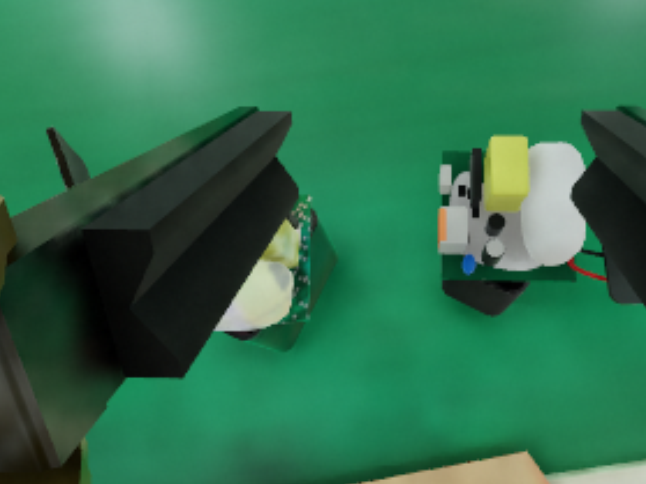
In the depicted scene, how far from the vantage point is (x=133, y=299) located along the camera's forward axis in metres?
0.07

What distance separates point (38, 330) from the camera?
0.185 ft

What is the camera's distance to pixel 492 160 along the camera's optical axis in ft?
0.56

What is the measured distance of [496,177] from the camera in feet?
0.55

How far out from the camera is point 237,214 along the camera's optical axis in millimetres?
98

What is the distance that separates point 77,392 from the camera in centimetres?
6.2

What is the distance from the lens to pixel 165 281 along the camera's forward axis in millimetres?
74

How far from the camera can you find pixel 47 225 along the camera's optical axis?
62 mm

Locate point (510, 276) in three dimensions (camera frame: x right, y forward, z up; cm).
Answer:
(6.6, 17.7, -1.2)

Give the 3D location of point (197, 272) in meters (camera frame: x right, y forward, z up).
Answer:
(-0.017, 0.080, -0.004)

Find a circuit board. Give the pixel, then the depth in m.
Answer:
(533,242), 0.165 m
